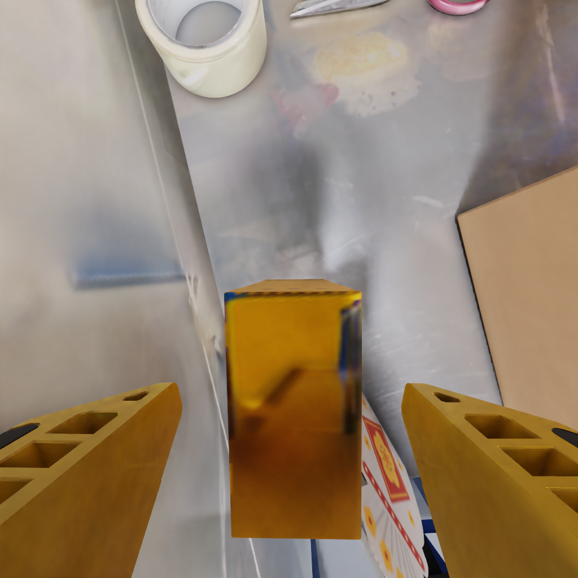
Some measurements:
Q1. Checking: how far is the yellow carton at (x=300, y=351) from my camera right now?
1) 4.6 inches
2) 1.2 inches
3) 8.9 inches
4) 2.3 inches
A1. 1)

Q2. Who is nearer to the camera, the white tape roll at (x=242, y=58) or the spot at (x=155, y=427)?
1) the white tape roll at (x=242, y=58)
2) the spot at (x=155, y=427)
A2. 2)

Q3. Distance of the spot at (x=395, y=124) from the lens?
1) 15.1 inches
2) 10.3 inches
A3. 2)

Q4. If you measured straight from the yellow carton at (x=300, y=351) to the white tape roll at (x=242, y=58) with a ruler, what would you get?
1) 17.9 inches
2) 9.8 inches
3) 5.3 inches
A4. 2)

